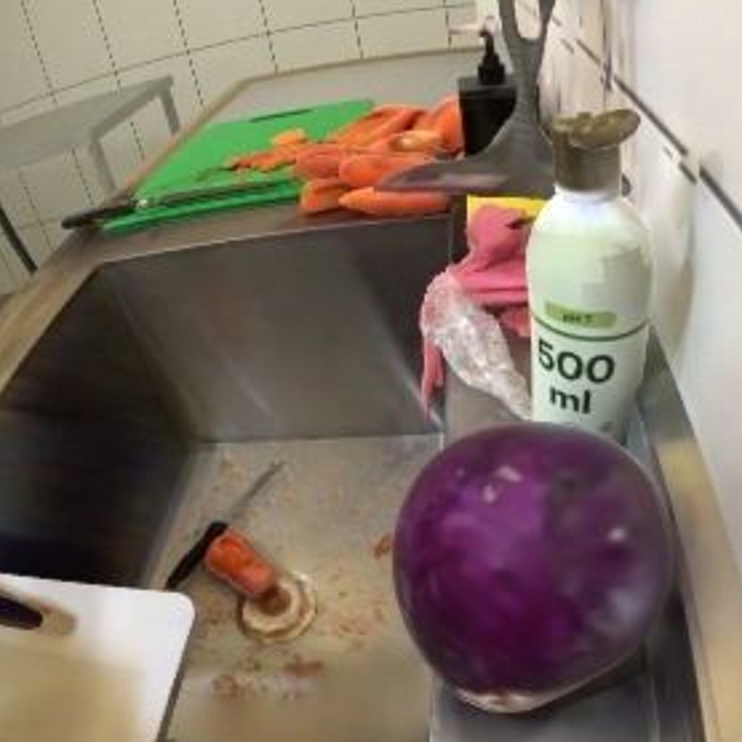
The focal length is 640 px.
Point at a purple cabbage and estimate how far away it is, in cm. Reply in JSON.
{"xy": [580, 537], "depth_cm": 20.1}
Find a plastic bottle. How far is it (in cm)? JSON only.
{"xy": [569, 385], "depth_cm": 27.6}
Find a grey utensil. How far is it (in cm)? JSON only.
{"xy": [513, 145], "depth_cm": 31.1}
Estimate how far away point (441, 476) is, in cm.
23.7
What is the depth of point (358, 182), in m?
0.625
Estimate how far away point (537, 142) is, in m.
0.304
